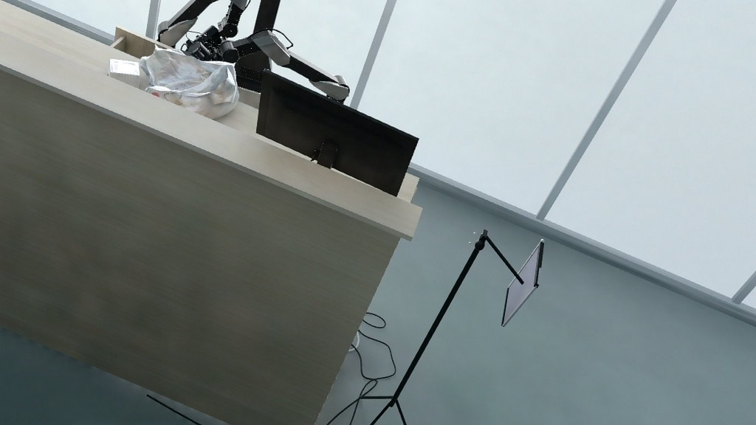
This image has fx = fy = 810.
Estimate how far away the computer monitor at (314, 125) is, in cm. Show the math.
True span ≈ 49.8 cm
Endpoints: (259, 101), (407, 168)
Span in the image = √((407 − 259)² + (168 − 101)²) = 162 px
Depth = focal length × true span / span in the image = 810 × 49.8 / 162 = 249.0 cm
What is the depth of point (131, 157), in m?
2.41
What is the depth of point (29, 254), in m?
2.77
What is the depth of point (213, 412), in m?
3.04
